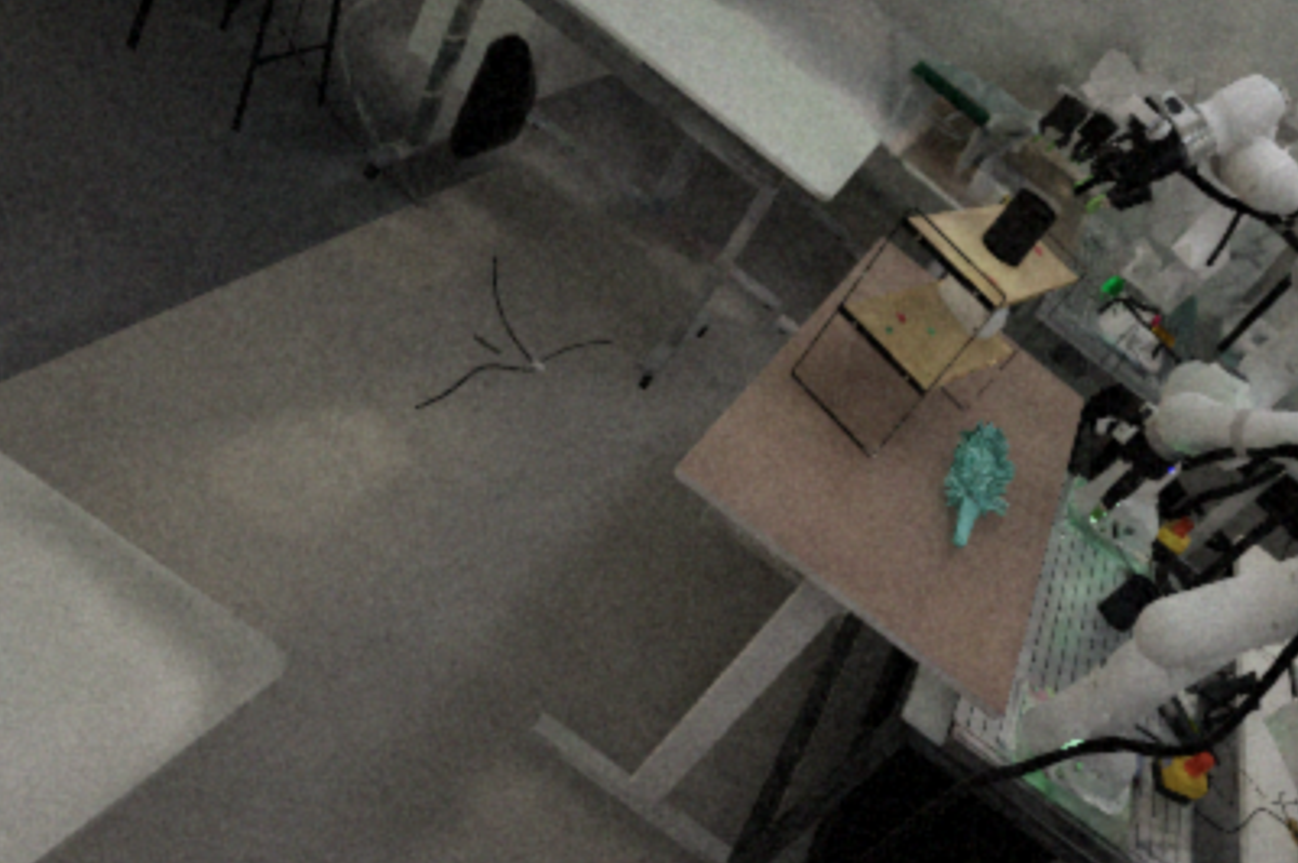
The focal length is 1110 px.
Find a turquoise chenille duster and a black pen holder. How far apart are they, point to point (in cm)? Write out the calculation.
Turquoise chenille duster: at (968, 485), depth ≈ 190.3 cm
Black pen holder: at (1010, 228), depth ≈ 178.7 cm
Offset in the image plane ≈ 40.7 cm
Depth offset = 190.3 - 178.7 = 11.6 cm
Straight-line distance = √(offset in the image plane² + depth offset²) = √(40.7² + 11.6²) = 42.3 cm
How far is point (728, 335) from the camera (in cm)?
361.2
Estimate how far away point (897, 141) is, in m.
3.286
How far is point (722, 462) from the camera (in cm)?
164.3
